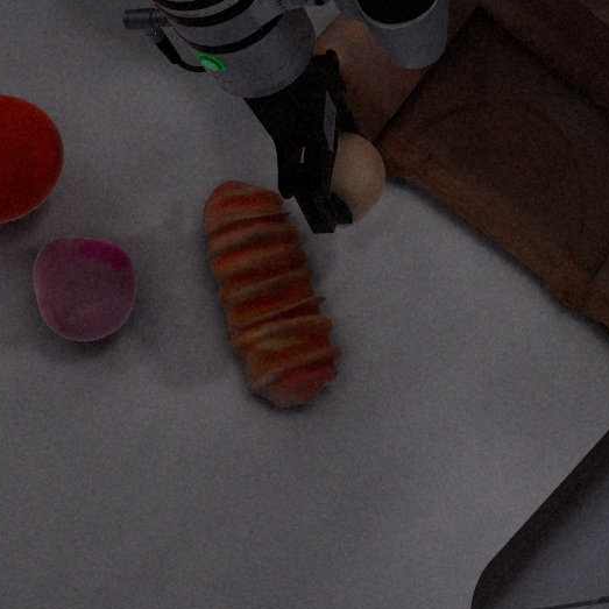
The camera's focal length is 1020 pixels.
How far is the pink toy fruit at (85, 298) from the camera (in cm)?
60.8
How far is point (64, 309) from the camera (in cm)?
59.4
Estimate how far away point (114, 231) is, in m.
0.675
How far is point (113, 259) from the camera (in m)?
0.612
